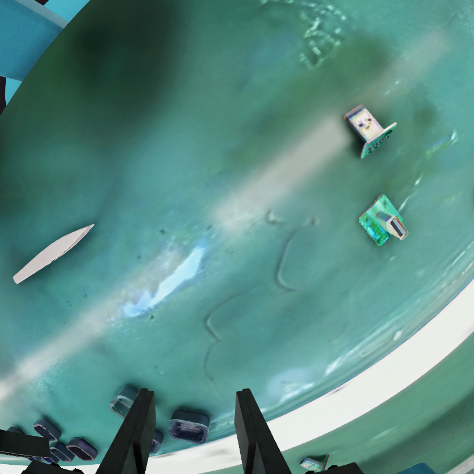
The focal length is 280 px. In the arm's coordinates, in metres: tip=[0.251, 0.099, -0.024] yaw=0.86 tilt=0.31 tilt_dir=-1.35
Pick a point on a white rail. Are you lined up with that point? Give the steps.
White rail: pixel (444, 341)
Going straight down, the gripper lands at: (210, 350)
Gap right in the image ≈ 0.177 m
Gap up in the image ≈ 0.003 m
Image right, in the arm's axes = (cos(yaw), sin(yaw)) = (cos(0.86), sin(0.86)) = (0.652, 0.758)
Image up, in the arm's axes = (-sin(yaw), cos(yaw)) = (-0.758, 0.652)
Move = gap right · image right + gap up · image up = 0.177 · (0.652, 0.758) + 0.003 · (-0.758, 0.652) = (0.113, 0.136) m
New position = tip + move = (0.251, 0.099) + (0.113, 0.136) = (0.364, 0.235) m
Length of the move = √(0.113² + 0.136²) = 0.177 m
Lined up (within 0.02 m)? 0.177 ≥ 0.02, so no
